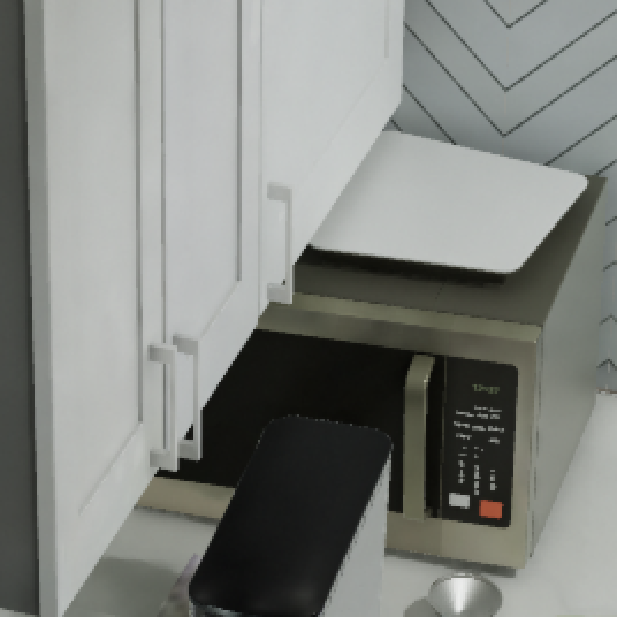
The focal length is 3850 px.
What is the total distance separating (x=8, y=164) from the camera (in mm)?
3543

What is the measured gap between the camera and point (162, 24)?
3753mm

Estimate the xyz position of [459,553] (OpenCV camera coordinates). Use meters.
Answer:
(0.175, 0.285, 4.491)

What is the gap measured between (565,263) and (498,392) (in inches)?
7.54

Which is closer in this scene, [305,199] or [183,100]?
[183,100]

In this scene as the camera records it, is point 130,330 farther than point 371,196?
No

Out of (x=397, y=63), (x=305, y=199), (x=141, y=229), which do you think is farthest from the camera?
(x=397, y=63)

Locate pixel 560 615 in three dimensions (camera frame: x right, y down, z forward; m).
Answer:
(0.289, 0.352, 4.430)

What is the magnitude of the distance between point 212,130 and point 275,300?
340mm

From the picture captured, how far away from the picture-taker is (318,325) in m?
4.39

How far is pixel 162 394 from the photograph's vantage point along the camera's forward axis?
397.7cm

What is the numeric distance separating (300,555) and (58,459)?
46.4cm

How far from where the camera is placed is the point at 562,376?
178.14 inches

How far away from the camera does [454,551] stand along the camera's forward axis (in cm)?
449.1

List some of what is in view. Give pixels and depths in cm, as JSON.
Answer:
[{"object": "dispenser cover", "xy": [270, 530], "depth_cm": 411.9}, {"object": "steel funnel", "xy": [461, 606], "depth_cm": 442.2}, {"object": "cabinet door", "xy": [109, 113], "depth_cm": 366.7}, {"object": "white tray", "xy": [436, 194], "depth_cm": 453.6}]

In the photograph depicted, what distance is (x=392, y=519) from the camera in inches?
176.95

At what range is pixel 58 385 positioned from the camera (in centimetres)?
365.5

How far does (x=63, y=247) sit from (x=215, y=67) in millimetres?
431
